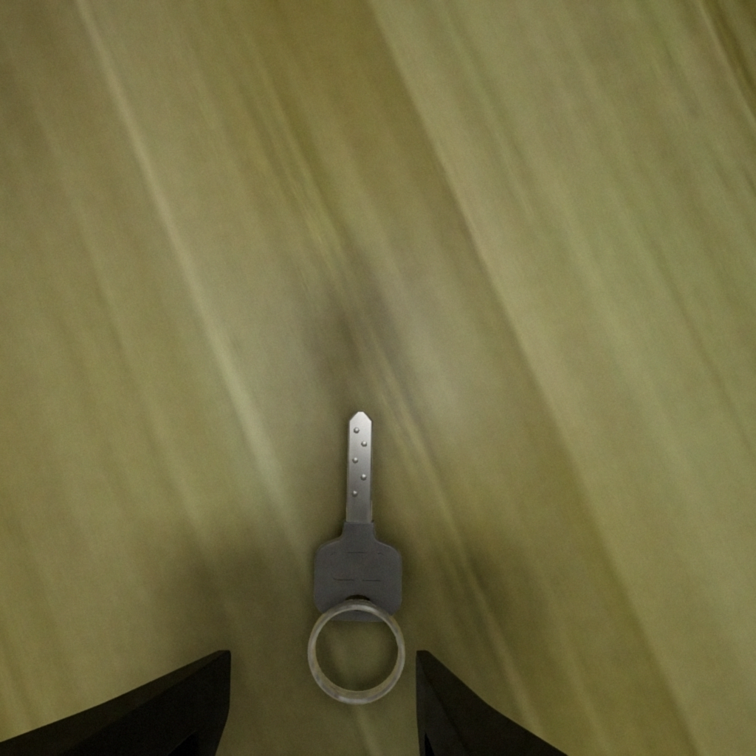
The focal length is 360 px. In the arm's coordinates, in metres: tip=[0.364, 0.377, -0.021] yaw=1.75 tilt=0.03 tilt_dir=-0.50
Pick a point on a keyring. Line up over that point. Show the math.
Keyring: pixel (342, 564)
Where the gripper would land: (336, 617)
Offset right in the picture ~ 0.002 m
Offset up in the picture ~ 0.015 m
Picture right, in the arm's axes = (cos(yaw), sin(yaw)) = (cos(1.75), sin(1.75)) = (-0.178, 0.984)
Picture up, in the arm's axes = (-sin(yaw), cos(yaw)) = (-0.984, -0.178)
Move = offset right * picture right + offset up * picture up = 0.002 * (-0.178, 0.984) + 0.015 * (-0.984, -0.178) = (-0.015, -0.001) m
Goal = tip + move = (0.364, 0.377) + (-0.015, -0.001) = (0.349, 0.376) m
Distance to move = sqrt((-0.015)**2 + (-0.001)**2) = 0.015 m
Lined up to begin with (within 0.02 m)? 0.015 < 0.02, so yes
